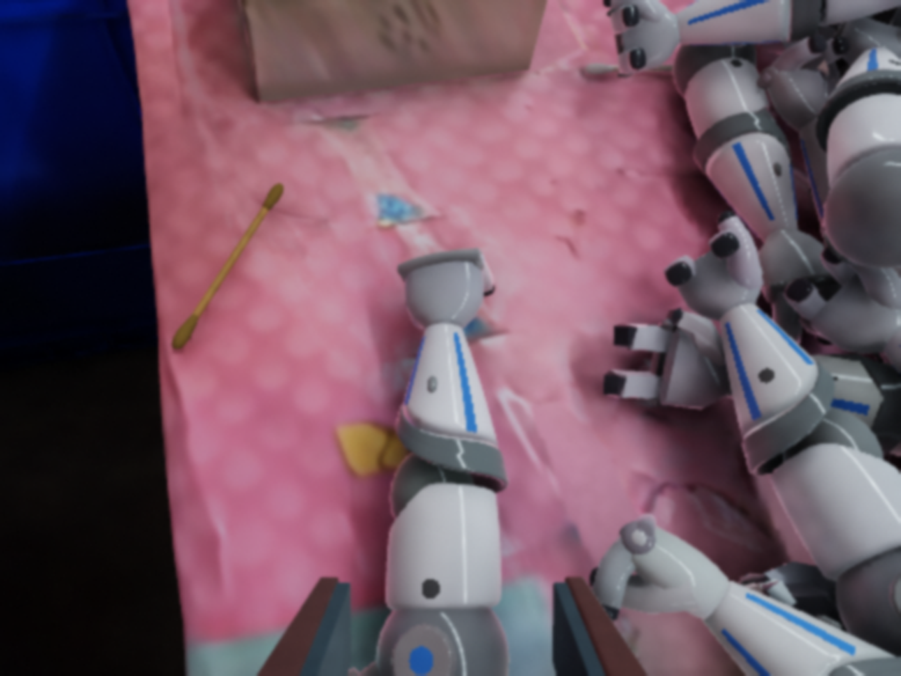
### what sideways move puts the gripper in line with the spot at pixel [447, 481]?
1 millimetre left.

### how much do we translate the arm in the plane perpendicular to the gripper's axis to target the spot at pixel [375, 155]
31 millimetres left and 136 millimetres up.

### Measure the gap from the fingertips to the spot at pixel [460, 375].
About 68 millimetres.

### gripper pushed 70 millimetres where it points... still short of the spot at pixel [447, 481]?
Nope.

### Looking at the wrist feed, should the fingers be moved up or down to point at the spot at pixel [447, 481]?
Up.

### Along the approach vector, what's the offset from the TCP to the spot at pixel [375, 155]?
About 125 millimetres.

